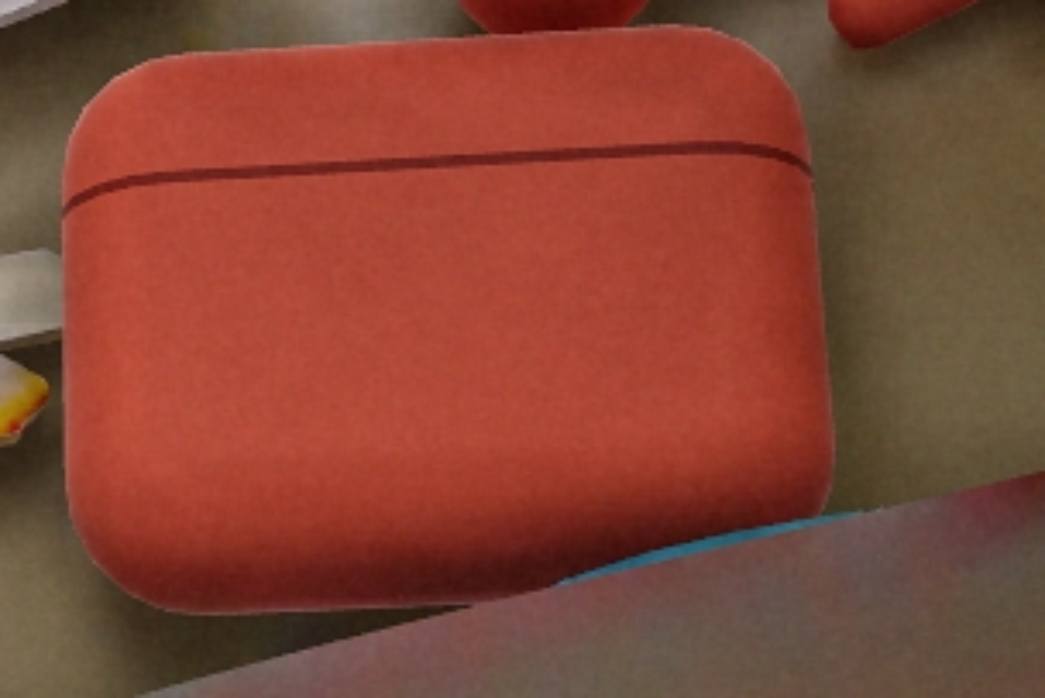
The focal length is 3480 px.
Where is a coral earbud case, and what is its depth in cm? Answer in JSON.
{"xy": [414, 300], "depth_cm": 25.1}
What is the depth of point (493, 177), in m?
0.253
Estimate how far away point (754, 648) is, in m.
0.231
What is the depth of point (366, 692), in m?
0.233
